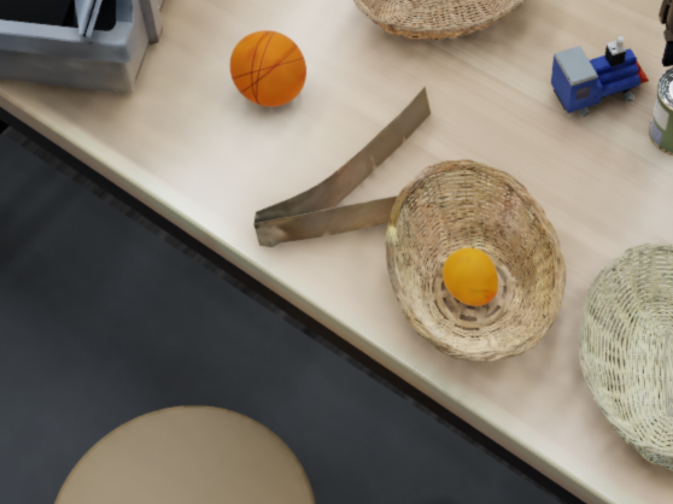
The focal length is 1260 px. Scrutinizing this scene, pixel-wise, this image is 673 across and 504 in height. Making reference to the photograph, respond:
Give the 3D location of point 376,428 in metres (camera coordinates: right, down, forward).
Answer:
(0.075, 0.328, 2.331)

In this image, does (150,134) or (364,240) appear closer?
(364,240)

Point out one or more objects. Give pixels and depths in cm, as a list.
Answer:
- small orange fruit (464, 275): 126.6 cm
- grey plastic storage bin (141, 22): 149.0 cm
- pale yellow basket (666, 358): 125.4 cm
- orange toy basketball (267, 81): 141.0 cm
- blue toy train (580, 93): 139.3 cm
- brown basket (440, 33): 145.5 cm

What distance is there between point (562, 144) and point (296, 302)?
0.35 meters

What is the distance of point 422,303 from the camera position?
130.7cm

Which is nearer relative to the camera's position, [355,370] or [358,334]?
[358,334]

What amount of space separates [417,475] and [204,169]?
1.02 meters

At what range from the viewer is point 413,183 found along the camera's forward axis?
130.9cm

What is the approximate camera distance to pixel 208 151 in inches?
56.96

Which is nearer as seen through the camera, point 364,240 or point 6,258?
point 364,240

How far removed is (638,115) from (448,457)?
102.4cm

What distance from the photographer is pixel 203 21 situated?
1553mm

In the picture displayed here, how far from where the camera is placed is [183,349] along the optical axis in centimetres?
245.7

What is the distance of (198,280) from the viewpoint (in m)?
2.54

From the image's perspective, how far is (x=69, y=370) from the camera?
245.4 centimetres

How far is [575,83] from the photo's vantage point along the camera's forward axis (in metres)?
1.38

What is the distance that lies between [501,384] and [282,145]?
0.39m

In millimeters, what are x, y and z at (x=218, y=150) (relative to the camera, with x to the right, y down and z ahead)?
(-135, -117, 1446)
